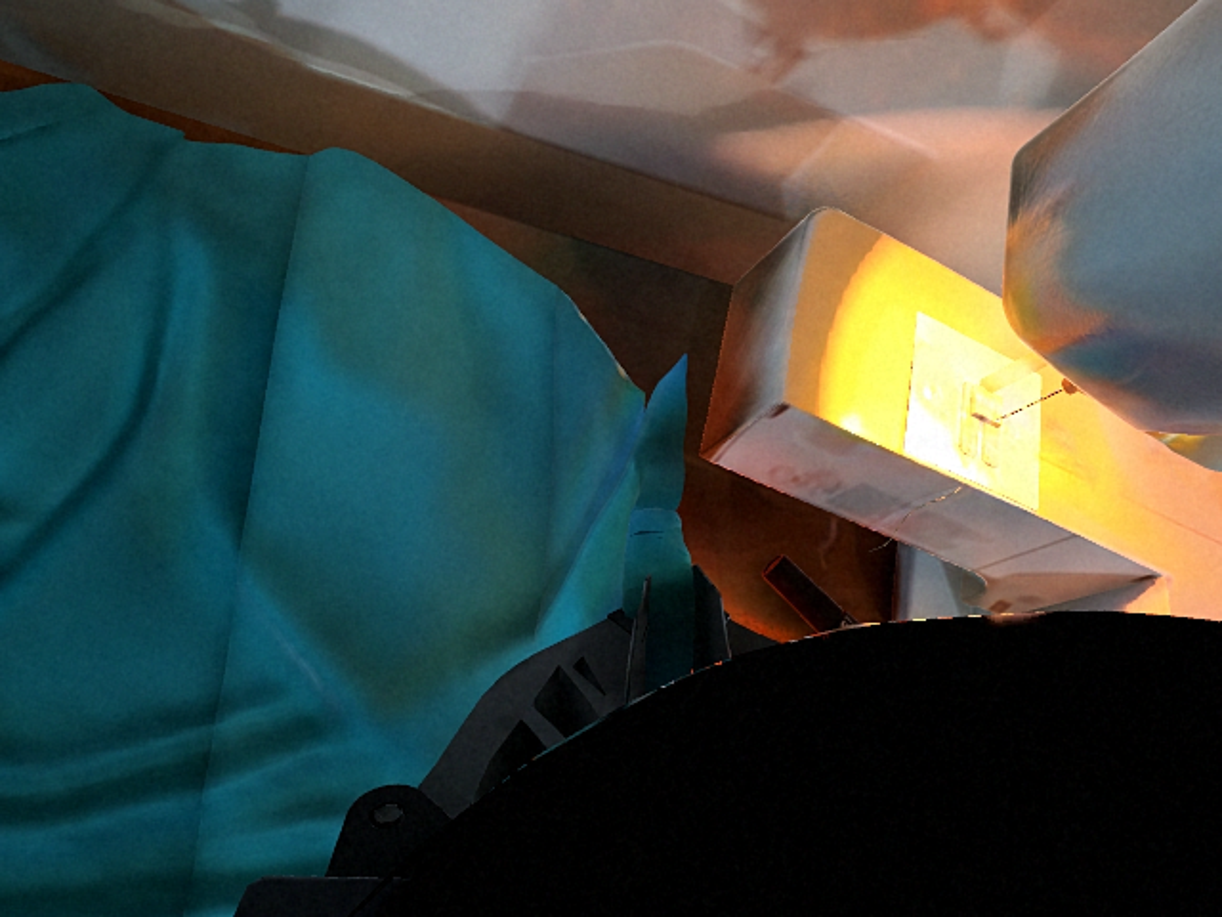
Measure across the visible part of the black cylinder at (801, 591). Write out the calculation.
Actual size ~ 3.4 cm
Edge pixels: (771, 561), (834, 624)
Apparent size = sqrt((834 - 771)**2 + (624 - 561)**2) = 89 px
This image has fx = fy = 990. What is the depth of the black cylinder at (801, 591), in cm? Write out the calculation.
Distance from the camera = focal length * actual size / apparent size = 990 * 3.4 / 89 = 37.8 cm
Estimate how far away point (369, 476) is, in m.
0.302
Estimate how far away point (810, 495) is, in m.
0.368
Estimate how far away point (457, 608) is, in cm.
27.3
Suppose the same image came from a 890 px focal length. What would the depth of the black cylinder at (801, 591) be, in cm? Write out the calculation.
Distance from the camera = focal length * actual size / apparent size = 890 * 3.4 / 89 = 34.0 cm
